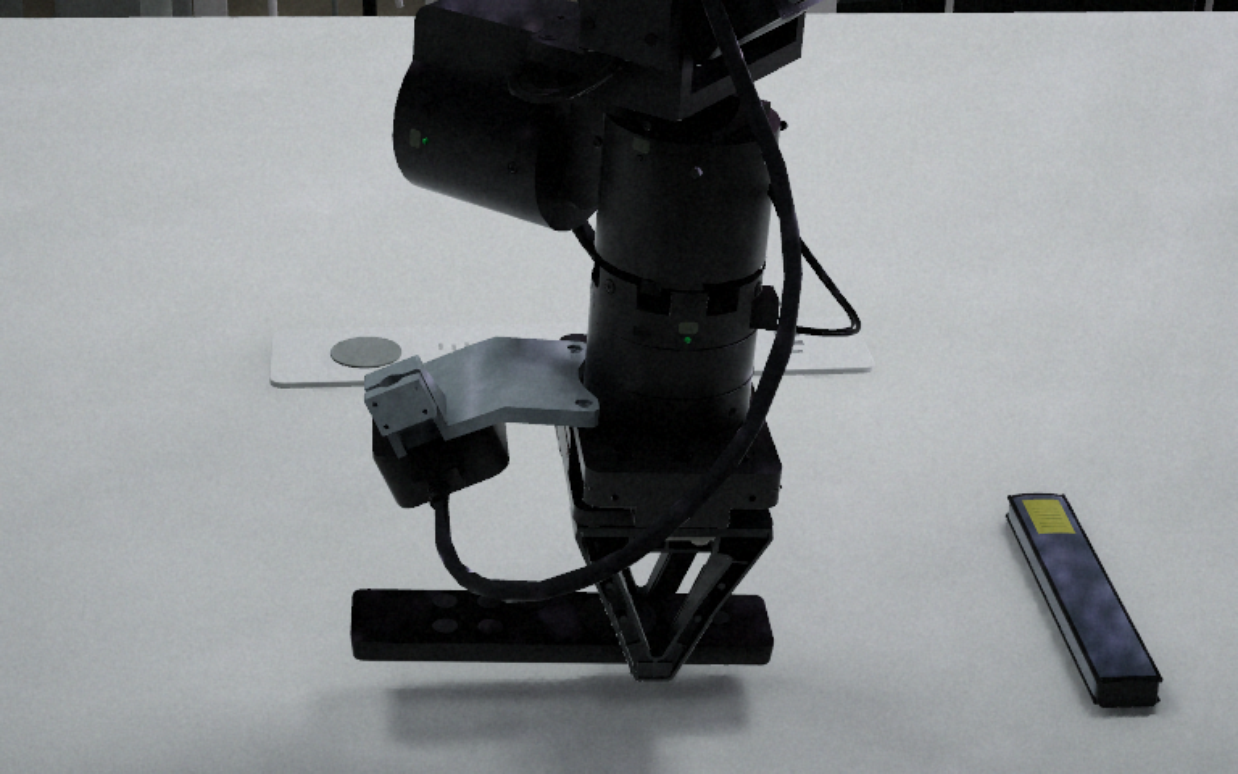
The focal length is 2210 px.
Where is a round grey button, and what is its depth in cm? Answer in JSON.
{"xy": [363, 347], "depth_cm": 105.8}
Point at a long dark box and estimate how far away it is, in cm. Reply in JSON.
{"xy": [1075, 605], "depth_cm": 84.6}
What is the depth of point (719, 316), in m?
0.71
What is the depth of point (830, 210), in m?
1.25
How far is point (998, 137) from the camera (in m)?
1.37
